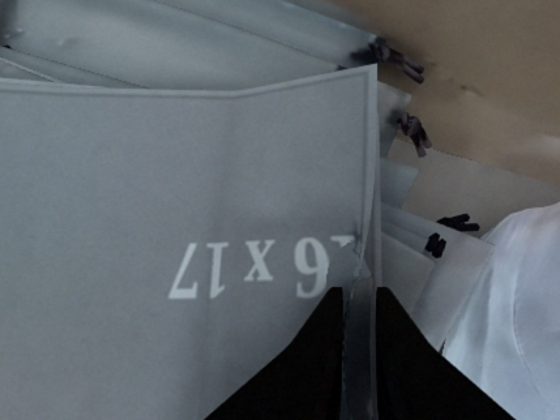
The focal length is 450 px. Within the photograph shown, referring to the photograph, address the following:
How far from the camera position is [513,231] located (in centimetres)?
18.6

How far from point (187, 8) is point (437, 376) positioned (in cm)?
19.1

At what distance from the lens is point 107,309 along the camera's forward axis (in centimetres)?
14.4

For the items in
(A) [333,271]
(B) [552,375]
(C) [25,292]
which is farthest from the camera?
(B) [552,375]

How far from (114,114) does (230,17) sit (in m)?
0.077

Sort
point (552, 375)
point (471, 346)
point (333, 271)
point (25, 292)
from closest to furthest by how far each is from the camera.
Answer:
1. point (333, 271)
2. point (25, 292)
3. point (552, 375)
4. point (471, 346)

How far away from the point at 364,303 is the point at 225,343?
0.045 m

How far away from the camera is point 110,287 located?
0.145m

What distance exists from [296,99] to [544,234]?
11.7 centimetres

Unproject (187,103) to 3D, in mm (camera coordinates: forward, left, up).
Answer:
(160, 31, 37)

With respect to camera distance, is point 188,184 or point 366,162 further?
point 188,184

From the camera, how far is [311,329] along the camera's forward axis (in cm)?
8.7

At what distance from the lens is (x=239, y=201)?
146mm

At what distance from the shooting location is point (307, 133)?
0.457 ft

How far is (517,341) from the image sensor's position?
6.70 inches

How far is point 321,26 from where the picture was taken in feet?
0.678

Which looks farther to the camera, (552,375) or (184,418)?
(552,375)

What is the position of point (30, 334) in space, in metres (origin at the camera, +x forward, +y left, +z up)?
(0.144, 0.069, -0.035)

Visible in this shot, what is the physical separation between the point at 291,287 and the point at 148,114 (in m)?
0.079

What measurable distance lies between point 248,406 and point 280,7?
0.188 meters

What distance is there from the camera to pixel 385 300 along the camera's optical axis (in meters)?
0.100

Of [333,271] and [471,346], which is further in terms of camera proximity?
[471,346]

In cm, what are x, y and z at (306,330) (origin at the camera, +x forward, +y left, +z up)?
(8.7, -0.5, -2.3)
